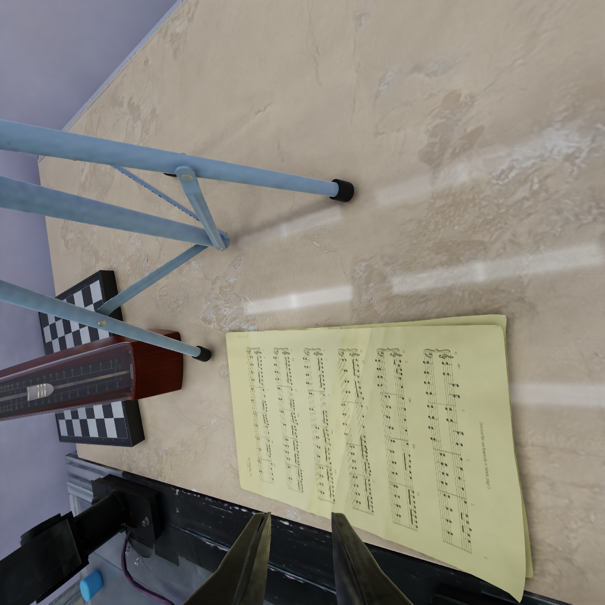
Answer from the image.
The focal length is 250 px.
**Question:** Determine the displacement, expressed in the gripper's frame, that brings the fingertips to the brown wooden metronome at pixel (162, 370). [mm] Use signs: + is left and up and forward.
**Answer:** 202, -112, 243

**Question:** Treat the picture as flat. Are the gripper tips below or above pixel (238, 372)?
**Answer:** below

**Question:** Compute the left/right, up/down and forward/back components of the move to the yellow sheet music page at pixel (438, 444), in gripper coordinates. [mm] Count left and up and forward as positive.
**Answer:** -118, -85, 99

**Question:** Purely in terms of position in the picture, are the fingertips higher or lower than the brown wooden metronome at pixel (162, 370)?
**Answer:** lower

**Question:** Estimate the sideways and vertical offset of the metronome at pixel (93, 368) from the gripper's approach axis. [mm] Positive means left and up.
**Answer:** 251, -74

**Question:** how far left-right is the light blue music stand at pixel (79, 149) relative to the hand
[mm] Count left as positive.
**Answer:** 114

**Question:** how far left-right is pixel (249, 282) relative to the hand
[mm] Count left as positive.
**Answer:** 68

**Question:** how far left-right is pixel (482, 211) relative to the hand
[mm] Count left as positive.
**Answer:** -147

